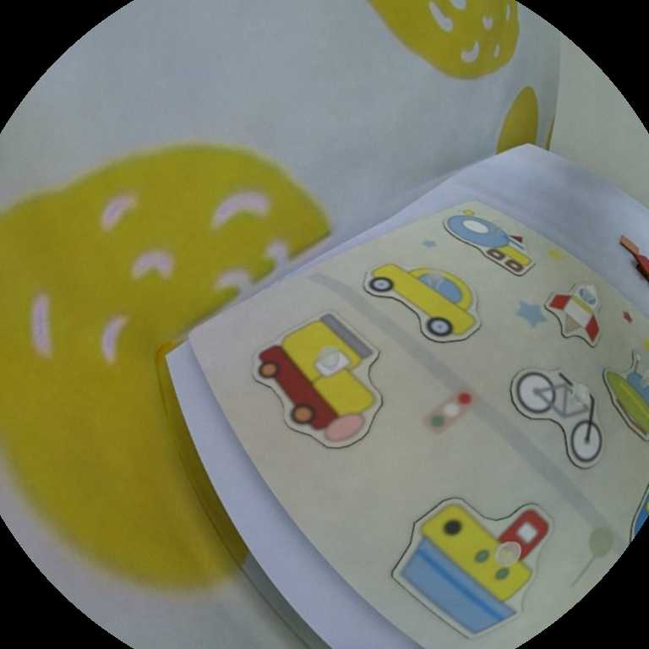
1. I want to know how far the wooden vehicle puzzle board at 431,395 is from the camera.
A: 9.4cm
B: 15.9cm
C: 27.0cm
A
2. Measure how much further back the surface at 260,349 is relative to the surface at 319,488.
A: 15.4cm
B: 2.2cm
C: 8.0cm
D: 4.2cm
D
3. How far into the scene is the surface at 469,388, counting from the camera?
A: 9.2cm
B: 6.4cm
A
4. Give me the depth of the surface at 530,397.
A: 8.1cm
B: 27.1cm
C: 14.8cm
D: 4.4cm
A
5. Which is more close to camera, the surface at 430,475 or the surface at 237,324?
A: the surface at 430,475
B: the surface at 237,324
A
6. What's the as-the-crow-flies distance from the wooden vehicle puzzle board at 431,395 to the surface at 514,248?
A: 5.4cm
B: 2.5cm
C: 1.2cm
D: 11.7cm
D
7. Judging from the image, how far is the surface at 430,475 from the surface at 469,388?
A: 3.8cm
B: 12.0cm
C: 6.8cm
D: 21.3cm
A
